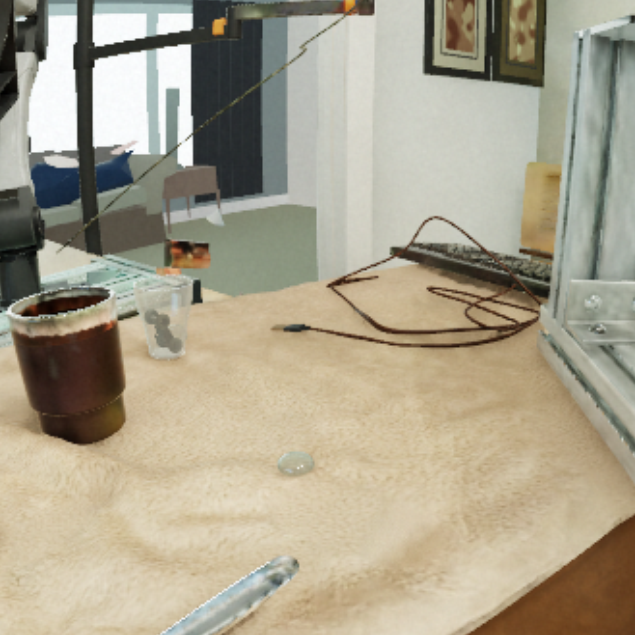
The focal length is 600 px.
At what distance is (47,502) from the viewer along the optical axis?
12.11 inches

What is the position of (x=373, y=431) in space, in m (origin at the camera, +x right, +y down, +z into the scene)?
(0.034, 0.070, 0.368)

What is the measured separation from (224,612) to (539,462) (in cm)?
20.0

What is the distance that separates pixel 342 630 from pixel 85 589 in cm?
11.8

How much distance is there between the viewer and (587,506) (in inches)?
11.04

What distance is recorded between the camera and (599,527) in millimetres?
263

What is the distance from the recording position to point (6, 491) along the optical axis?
1.024 feet

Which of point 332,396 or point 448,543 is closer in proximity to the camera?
point 448,543

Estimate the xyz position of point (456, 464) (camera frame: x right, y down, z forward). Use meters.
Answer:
(0.077, 0.084, 0.329)

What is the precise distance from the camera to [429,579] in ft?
0.79

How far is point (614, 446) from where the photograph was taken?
0.33m

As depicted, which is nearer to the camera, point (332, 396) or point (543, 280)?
point (332, 396)

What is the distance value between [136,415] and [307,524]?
172 mm

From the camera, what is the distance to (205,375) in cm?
46.8

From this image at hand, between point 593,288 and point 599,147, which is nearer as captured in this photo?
point 599,147

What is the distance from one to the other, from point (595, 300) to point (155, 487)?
1.067 feet

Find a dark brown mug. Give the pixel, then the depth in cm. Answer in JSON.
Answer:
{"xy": [68, 331], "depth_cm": 33.8}

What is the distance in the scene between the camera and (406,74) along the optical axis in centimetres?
204.9
